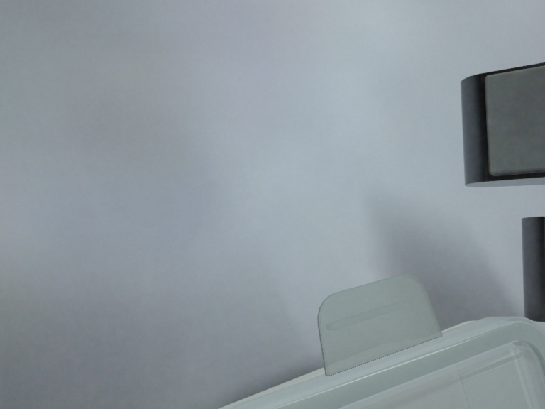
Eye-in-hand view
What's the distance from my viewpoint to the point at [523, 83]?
about 0.151 m

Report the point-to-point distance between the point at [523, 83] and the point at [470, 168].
about 0.025 m

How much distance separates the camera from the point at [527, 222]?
about 0.170 m

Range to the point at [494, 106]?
about 0.154 m

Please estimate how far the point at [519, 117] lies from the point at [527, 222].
about 0.034 m

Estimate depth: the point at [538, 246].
about 0.166 m

